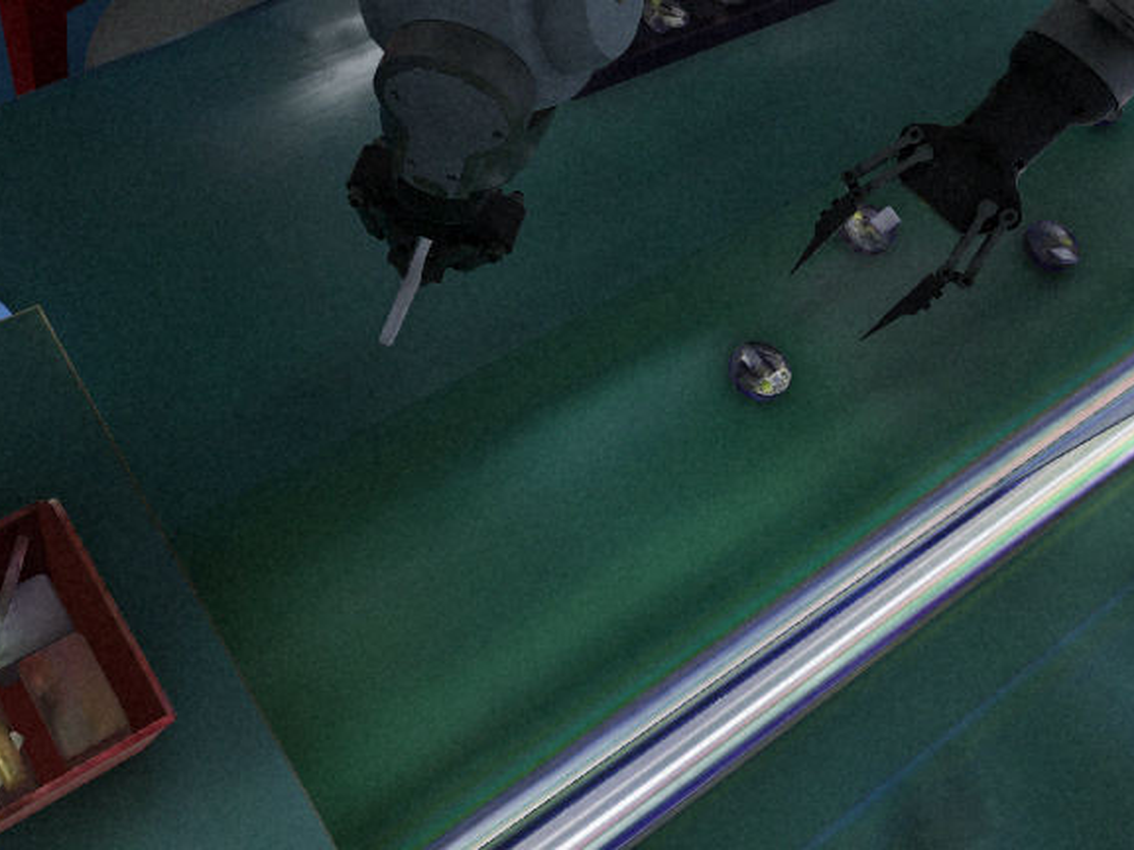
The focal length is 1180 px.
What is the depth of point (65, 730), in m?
0.49
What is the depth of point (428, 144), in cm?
44.3
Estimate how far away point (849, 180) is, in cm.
76.5
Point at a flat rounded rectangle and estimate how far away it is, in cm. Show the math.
Position in the image: (67, 685)
Endpoints: (41, 717), (108, 682)
Span in the image = √((108 - 41)² + (717 - 682)²) = 76 px
True span ≈ 3.0 cm
Depth = focal length × true span / span in the image = 1180 × 3.0 / 76 = 46.6 cm
